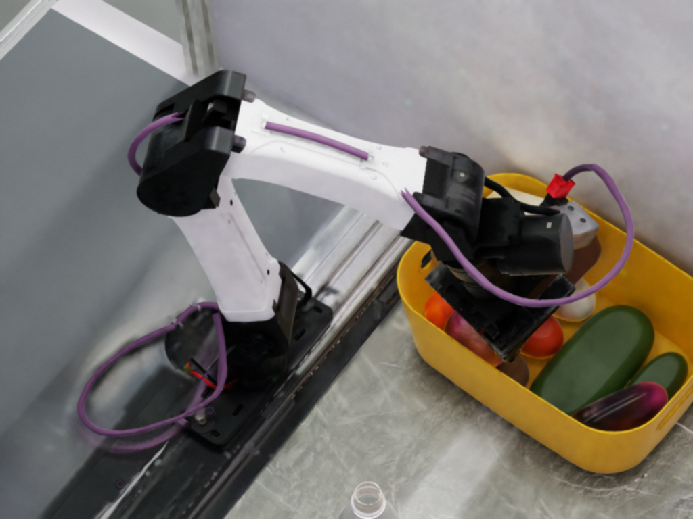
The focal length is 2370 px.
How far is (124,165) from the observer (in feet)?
8.63

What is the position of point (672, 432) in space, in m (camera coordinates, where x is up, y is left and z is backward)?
(-0.178, -0.333, -2.424)

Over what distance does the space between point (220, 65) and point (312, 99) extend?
0.439 feet

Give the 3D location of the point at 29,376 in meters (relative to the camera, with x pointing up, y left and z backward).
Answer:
(-0.123, 0.333, -2.487)

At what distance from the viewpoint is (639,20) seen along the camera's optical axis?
214.7 cm

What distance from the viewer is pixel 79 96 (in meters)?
2.69

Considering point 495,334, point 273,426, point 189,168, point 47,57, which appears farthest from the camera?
point 47,57

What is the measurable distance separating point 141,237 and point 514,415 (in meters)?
0.47

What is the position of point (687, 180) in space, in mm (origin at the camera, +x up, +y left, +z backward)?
(76, -330, -2290)

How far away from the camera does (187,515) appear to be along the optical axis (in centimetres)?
239.3

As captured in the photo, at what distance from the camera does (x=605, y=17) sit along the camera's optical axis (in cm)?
217.6

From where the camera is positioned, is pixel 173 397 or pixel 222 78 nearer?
pixel 222 78

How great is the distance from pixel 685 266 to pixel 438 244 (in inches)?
14.05

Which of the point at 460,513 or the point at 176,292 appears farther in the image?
the point at 176,292

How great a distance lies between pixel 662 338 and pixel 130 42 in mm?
712

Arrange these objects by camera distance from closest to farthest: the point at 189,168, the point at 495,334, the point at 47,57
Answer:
the point at 189,168 → the point at 495,334 → the point at 47,57

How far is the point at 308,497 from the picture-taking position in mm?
2399

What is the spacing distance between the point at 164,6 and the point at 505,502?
62.18 inches

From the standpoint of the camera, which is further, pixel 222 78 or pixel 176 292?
pixel 176 292

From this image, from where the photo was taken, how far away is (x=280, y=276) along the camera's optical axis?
2.35 meters

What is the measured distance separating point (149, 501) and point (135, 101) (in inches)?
19.99

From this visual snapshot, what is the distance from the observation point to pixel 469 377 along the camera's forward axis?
2.41 meters

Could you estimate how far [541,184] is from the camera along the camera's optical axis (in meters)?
2.45
